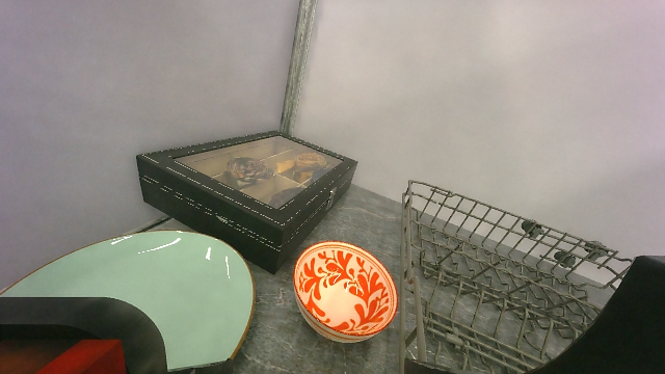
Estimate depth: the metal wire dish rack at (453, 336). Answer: ~259 mm
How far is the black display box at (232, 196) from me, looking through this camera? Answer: ~278 mm
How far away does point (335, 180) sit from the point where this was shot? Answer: ~407 mm
